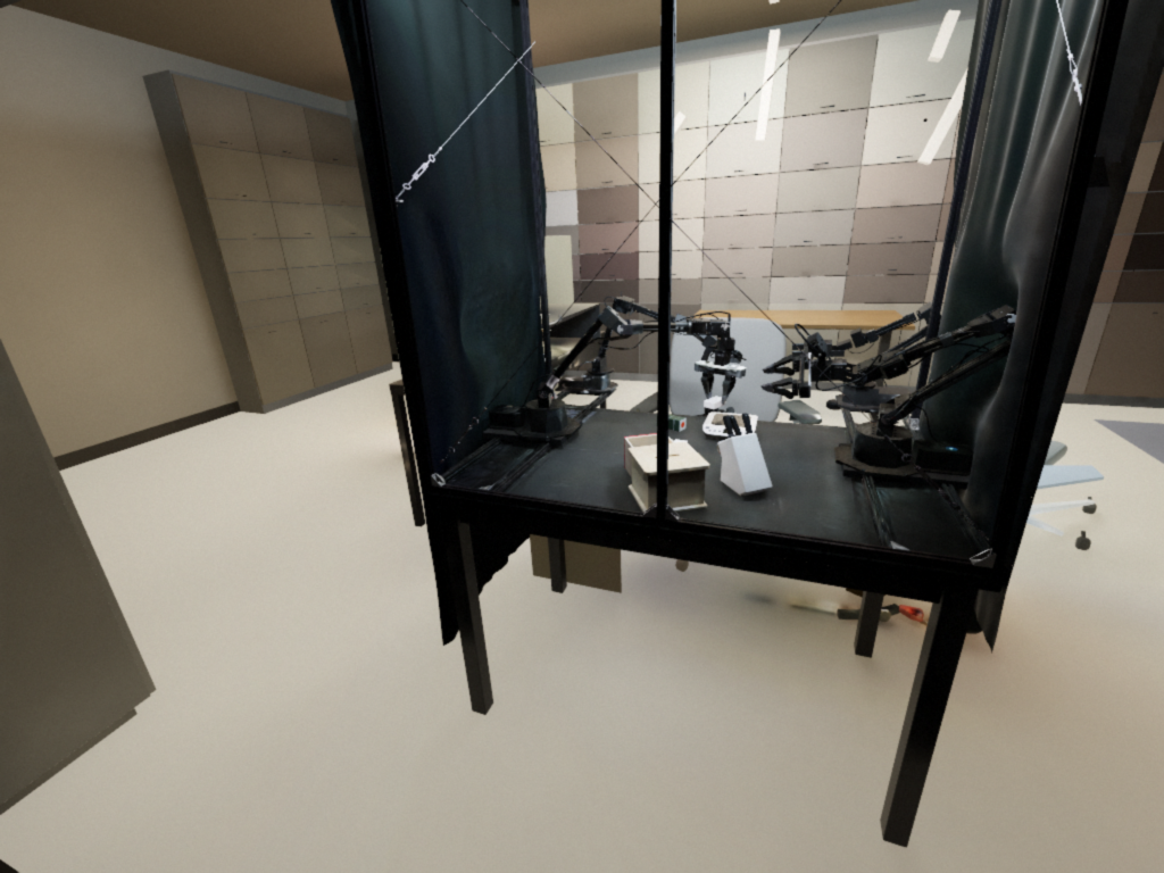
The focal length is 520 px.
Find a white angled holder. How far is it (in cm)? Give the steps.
Position in the image: (745, 480)
Edges: (732, 436), (750, 494)
Apparent size = √((750 − 732)² + (494 − 436)²) = 61 px
True size ≈ 14.3 cm
Depth = focal length × true size / apparent size = 520 × 14.3 / 61 = 121.9 cm
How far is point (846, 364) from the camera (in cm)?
126.3
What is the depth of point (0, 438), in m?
1.282
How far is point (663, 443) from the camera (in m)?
1.048
